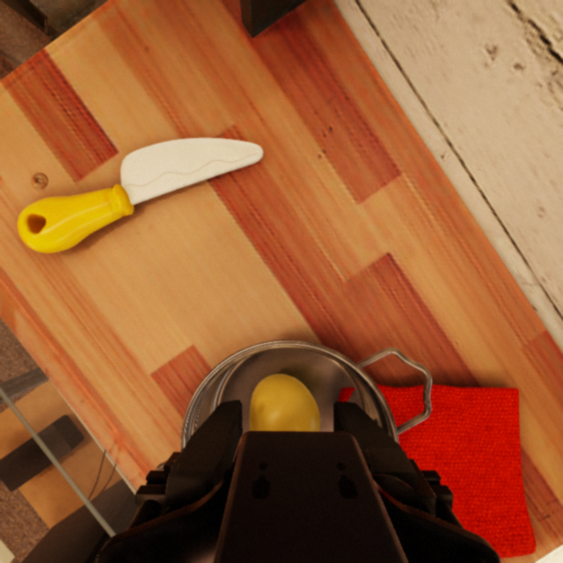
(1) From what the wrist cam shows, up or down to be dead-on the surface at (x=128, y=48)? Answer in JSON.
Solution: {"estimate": "up"}
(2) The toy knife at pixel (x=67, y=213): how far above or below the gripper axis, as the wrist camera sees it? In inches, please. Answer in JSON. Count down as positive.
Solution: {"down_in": -4.0}
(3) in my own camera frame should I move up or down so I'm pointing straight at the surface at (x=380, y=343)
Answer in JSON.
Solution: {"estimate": "up"}
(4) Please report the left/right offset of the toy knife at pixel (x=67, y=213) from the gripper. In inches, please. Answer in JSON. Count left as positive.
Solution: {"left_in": 4.3}
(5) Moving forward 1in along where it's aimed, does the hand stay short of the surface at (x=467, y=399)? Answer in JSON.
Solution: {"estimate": false}
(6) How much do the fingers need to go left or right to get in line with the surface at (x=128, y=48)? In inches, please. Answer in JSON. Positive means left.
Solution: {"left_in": 3.3}
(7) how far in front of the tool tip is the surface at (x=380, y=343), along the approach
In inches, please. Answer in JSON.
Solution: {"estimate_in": 0.9}
